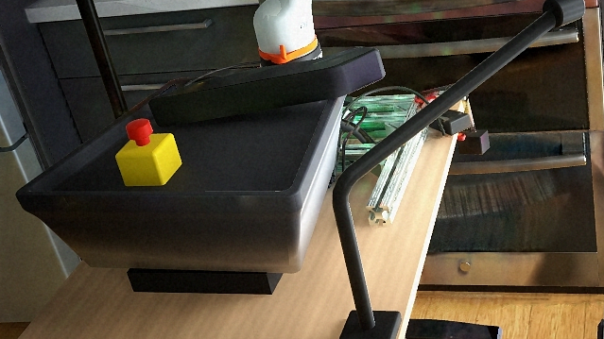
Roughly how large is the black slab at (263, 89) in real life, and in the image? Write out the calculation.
Physical size: about 40.6 cm
Endpoints: (151, 112), (382, 65)
Size in the image = sqrt((382 - 151)^2 + (112 - 65)^2) = 236 px
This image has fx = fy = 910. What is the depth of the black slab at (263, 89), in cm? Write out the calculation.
Distance = focal length * physical size / size in the image = 910 * 40.6 / 236 = 156.6 cm
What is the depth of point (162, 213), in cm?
131.4
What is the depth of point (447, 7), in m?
1.96
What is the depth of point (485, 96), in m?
2.12
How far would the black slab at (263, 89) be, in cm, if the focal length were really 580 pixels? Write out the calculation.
Distance = focal length * physical size / size in the image = 580 * 40.6 / 236 = 99.8 cm
